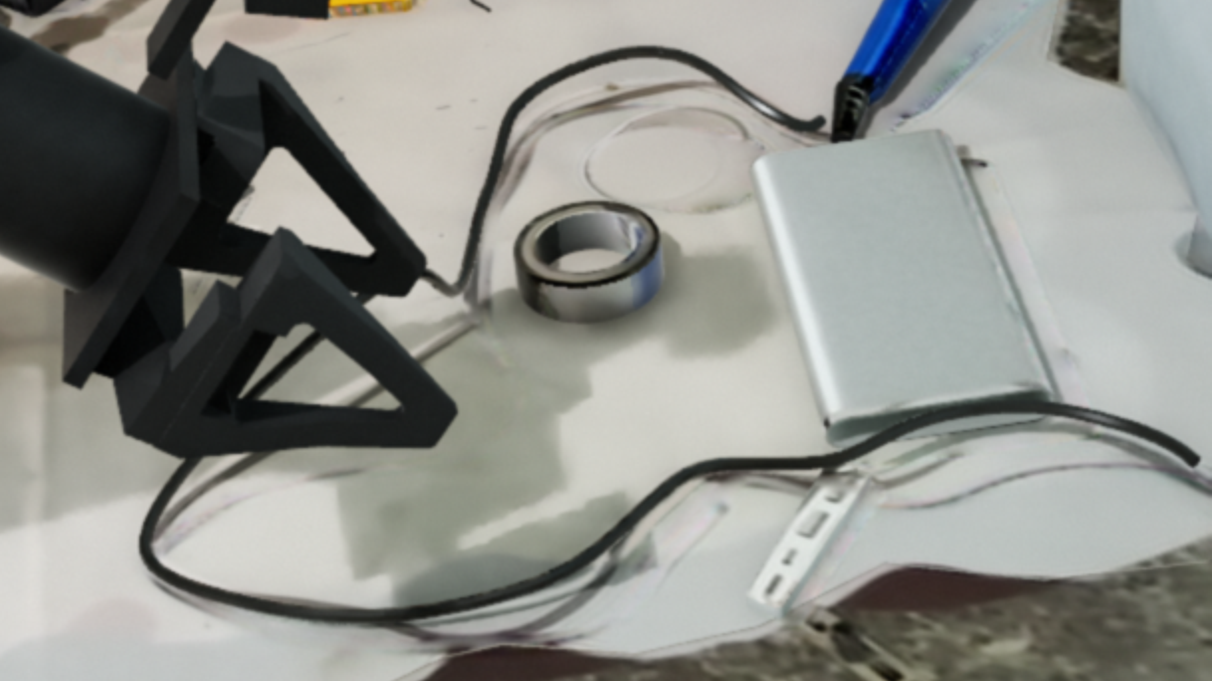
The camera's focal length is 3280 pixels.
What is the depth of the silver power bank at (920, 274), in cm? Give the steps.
Physical size: about 7.3 cm
Edge pixels: (790, 312), (996, 253)
Apparent size = sqrt((996 - 790)^2 + (312 - 253)^2) = 214 px
Depth = focal length * physical size / apparent size = 3280 * 7.3 / 214 = 111.9 cm
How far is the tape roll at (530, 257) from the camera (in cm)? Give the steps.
Physical size: about 5.0 cm
Edge pixels: (515, 270), (662, 254)
Apparent size = sqrt((662 - 515)^2 + (270 - 254)^2) = 148 px
Depth = focal length * physical size / apparent size = 3280 * 5.0 / 148 = 110.8 cm
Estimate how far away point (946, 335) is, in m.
1.06
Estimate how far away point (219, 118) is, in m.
0.91
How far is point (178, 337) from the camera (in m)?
0.90
